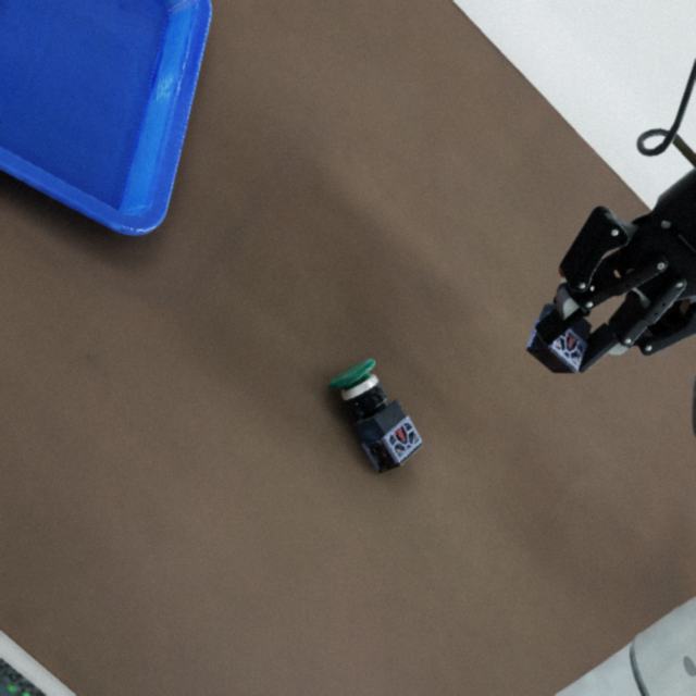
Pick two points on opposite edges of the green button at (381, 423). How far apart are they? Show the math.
True size: about 8.2 cm
Endpoints: (349, 367), (403, 462)
Size in pixels = sqrt((403 - 349)^2 + (462 - 367)^2) = 109 px
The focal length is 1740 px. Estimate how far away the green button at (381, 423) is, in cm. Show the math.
Depth = focal length * true size / size in pixels = 1740 * 8.2 / 109 = 130.9 cm
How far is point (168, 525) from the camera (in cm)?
116.5
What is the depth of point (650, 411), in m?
1.540
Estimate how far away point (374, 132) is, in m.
1.460
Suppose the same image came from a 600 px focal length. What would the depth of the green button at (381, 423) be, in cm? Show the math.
Depth = focal length * true size / size in pixels = 600 * 8.2 / 109 = 45.1 cm
